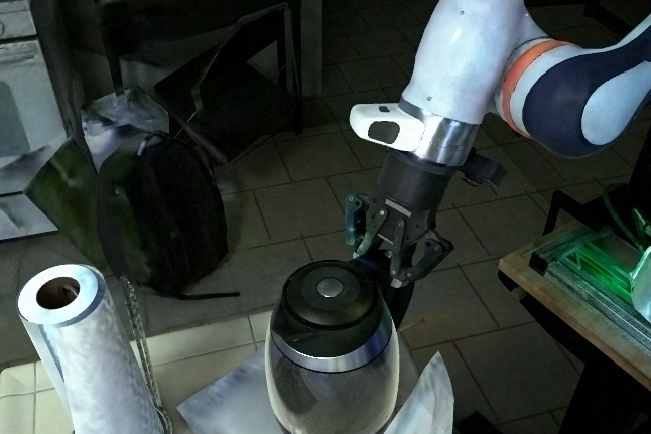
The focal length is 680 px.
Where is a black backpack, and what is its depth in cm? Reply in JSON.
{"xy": [142, 225], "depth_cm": 207.5}
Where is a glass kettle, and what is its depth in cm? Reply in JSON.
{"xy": [320, 360], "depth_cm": 70.0}
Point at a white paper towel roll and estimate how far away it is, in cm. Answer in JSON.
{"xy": [78, 356], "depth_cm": 65.7}
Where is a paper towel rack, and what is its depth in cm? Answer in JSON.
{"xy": [136, 310], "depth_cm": 77.2}
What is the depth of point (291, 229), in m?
2.563
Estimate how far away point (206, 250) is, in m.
2.280
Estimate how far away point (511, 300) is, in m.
2.255
